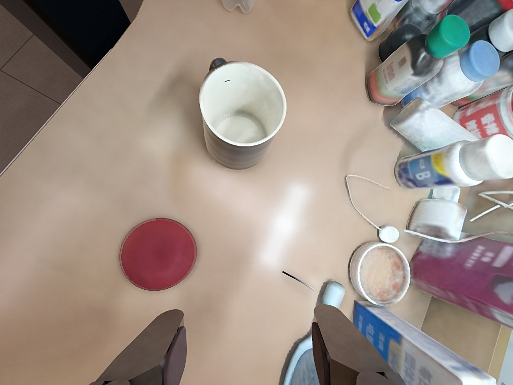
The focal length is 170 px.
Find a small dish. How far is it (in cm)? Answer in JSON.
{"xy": [383, 263], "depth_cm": 28.0}
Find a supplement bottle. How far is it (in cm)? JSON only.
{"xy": [396, 75], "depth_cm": 26.2}
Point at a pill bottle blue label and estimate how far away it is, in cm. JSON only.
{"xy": [443, 163], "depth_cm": 23.8}
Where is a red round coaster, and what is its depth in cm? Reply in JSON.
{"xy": [150, 268], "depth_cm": 22.9}
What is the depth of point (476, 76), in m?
0.241
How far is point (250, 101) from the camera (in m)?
0.238
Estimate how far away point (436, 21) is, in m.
0.312
